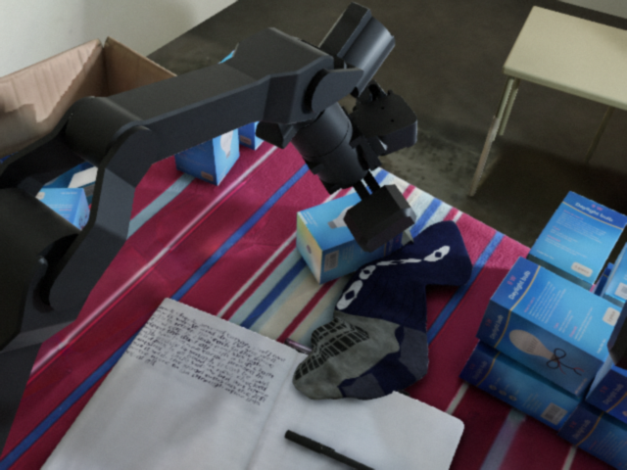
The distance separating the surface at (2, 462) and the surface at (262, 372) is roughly 0.3 m.
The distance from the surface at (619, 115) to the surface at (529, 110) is 0.3 m.
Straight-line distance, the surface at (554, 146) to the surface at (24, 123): 1.6 m.
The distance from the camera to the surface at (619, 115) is 2.3 m.
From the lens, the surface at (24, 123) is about 1.2 m away.
